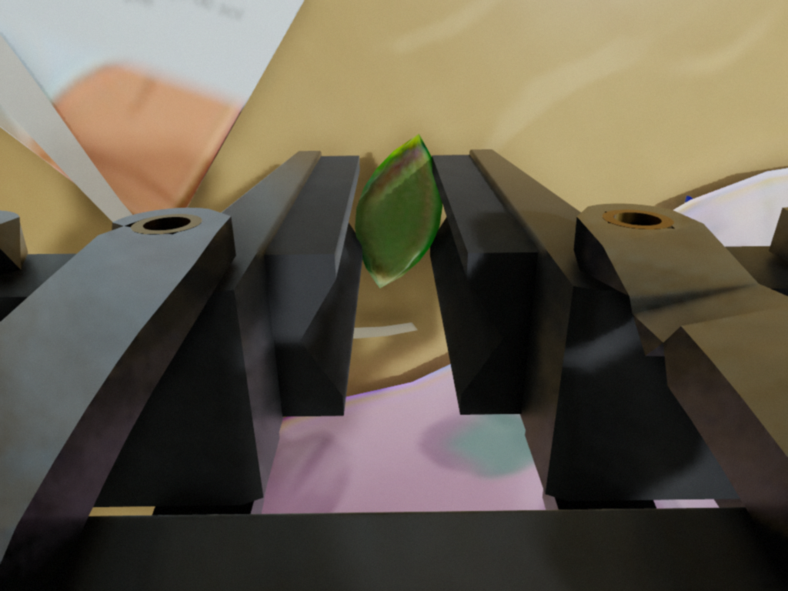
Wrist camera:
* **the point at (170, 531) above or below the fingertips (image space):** below
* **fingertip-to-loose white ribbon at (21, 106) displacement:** 7 cm left / 2 cm up / 1 cm forward
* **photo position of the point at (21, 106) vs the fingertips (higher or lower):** higher
